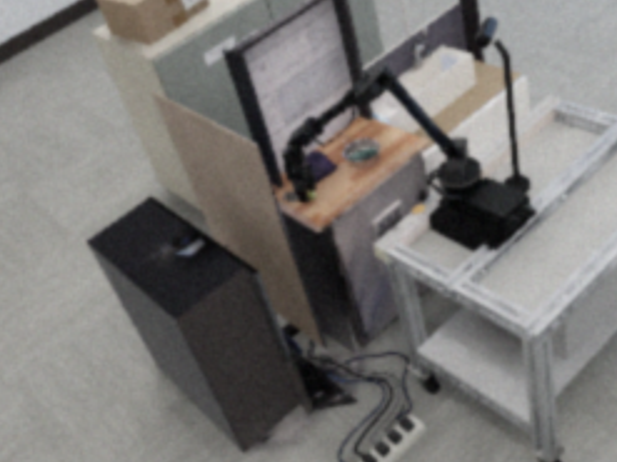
Operator: The spot at pixel (291, 156) is how far from the camera?
Robot: Around 1.82 m
Operator: Tell me: the spot at pixel (608, 63) or the spot at pixel (413, 173), which is nearer the camera?
Robot: The spot at pixel (413, 173)
Operator: I'd like the distance from the camera to the spot at pixel (198, 33).
Robot: Around 2.37 m
Operator: How far away from the viewer does the spot at pixel (23, 216) sit?
Robot: Around 3.13 m
Operator: Which is nearer to the camera, would you say: the spot at pixel (510, 171) or the spot at pixel (31, 318)?
Robot: The spot at pixel (510, 171)
Operator: How far apart are the spot at pixel (608, 63) and the spot at pixel (413, 173) in real space, point to point?
Robot: Around 1.34 m
